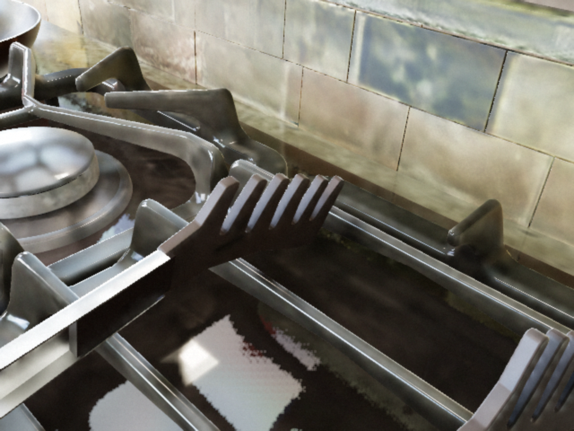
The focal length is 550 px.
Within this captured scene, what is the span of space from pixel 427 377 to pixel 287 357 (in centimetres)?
5.7

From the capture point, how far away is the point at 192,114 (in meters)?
0.324

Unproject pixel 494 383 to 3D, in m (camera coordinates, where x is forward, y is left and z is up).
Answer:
(0.221, -0.084, -0.068)

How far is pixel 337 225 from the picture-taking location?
0.718 ft

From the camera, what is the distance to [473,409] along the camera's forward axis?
0.211 metres

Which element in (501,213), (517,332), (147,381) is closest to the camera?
(147,381)

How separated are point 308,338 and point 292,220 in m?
0.067

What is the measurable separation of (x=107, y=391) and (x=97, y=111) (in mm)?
270

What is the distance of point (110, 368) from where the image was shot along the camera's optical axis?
0.219 metres

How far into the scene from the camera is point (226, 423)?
0.201 metres

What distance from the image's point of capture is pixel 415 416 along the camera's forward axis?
207mm

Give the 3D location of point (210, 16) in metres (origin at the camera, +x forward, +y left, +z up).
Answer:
(0.450, 0.063, 0.163)

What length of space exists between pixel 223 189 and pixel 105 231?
0.167 meters

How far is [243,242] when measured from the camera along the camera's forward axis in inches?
6.84

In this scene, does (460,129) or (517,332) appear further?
(460,129)

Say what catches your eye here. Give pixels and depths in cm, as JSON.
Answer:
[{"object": "burner cap", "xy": [46, 153], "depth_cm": 30.1}, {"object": "stovetop grate", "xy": [208, 117], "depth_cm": 32.6}]

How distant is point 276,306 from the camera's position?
0.590 feet

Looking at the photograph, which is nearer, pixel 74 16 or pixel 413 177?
pixel 413 177
